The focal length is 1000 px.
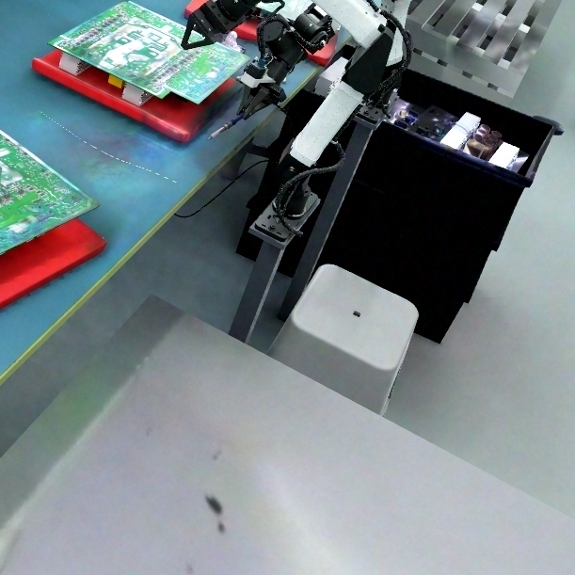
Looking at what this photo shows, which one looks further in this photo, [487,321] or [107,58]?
[487,321]

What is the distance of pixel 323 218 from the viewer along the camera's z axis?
9.051ft

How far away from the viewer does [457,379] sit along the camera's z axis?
3.05 meters

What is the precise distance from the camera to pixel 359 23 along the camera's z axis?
1.76 m

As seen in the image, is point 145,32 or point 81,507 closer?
point 81,507

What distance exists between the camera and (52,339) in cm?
266.7

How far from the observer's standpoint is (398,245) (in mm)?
2993

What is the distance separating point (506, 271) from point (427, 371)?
71.9 centimetres

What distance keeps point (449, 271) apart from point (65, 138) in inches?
53.94

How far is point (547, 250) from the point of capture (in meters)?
3.77

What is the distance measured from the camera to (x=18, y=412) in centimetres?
245.7

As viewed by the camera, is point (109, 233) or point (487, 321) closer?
point (109, 233)

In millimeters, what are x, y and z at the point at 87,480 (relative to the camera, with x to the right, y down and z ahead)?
(-347, 333, 1761)

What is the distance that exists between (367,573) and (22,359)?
0.72 meters

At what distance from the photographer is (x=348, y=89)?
6.016 ft

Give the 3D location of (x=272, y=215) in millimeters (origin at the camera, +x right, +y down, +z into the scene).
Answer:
(-30, -145, 2021)

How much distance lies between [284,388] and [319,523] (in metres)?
0.32
